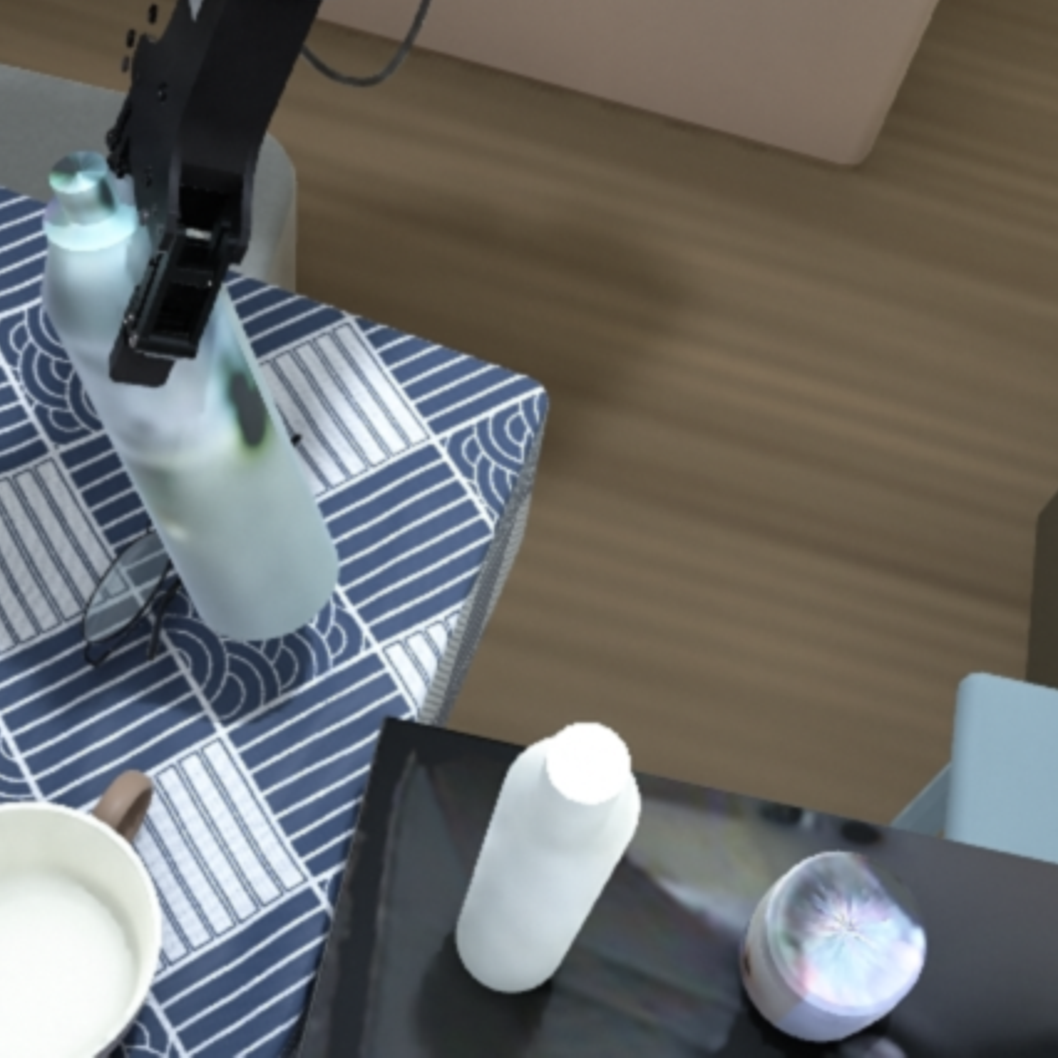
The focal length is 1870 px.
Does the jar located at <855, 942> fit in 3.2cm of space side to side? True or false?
False.
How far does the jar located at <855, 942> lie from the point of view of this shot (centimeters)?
Roughly 67.8cm.
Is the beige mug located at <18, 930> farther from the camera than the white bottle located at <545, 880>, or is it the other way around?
The beige mug.
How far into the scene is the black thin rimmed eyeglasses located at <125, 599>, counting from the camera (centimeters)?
Roughly 78.7cm.
